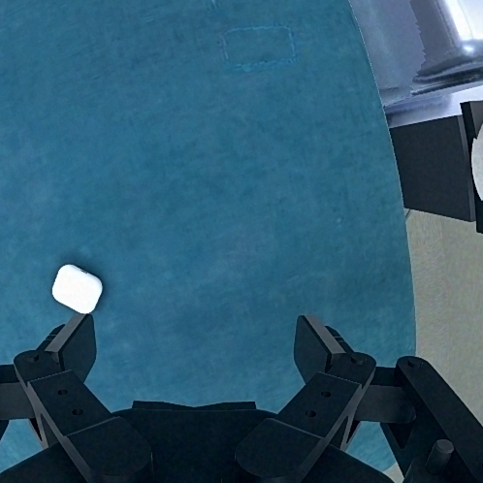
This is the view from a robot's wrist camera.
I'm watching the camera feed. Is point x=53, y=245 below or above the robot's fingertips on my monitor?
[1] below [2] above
2
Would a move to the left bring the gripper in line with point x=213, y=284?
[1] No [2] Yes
1
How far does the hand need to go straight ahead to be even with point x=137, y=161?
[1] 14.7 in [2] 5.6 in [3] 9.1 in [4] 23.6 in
3
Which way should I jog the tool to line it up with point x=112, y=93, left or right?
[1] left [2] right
1
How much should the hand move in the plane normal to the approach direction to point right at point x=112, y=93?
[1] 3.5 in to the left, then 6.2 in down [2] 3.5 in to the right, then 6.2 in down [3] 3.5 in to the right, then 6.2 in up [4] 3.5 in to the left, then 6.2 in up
4
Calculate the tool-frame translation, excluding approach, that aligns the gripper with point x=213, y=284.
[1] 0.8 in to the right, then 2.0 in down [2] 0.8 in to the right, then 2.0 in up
1
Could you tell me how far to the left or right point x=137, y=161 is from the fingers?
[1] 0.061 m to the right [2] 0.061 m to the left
2
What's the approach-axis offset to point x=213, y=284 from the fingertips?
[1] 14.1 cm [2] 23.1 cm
2
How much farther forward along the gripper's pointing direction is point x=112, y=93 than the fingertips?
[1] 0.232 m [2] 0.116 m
1
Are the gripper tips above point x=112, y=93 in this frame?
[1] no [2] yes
1
